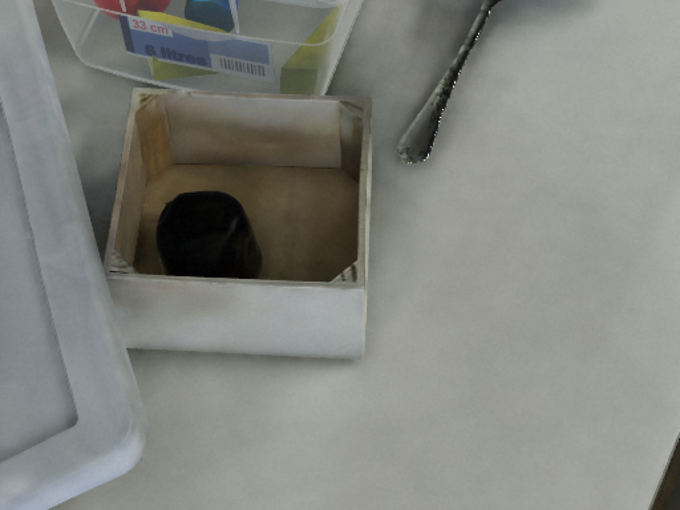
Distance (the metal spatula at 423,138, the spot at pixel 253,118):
106mm
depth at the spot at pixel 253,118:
910mm
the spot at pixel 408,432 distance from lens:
840mm
